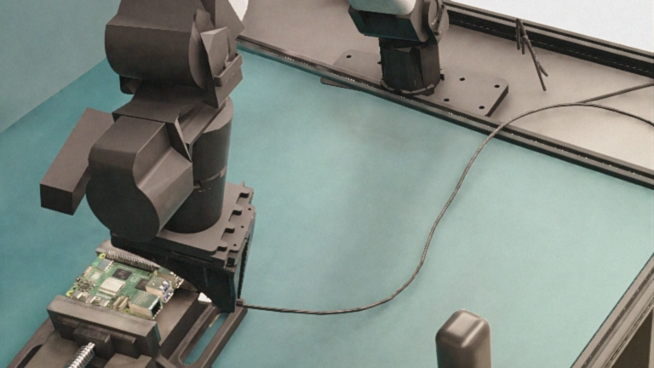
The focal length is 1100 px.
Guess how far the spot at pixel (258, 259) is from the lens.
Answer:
1026 mm.
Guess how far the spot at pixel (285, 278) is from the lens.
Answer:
1001 mm.
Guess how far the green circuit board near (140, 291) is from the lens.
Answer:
915 mm.
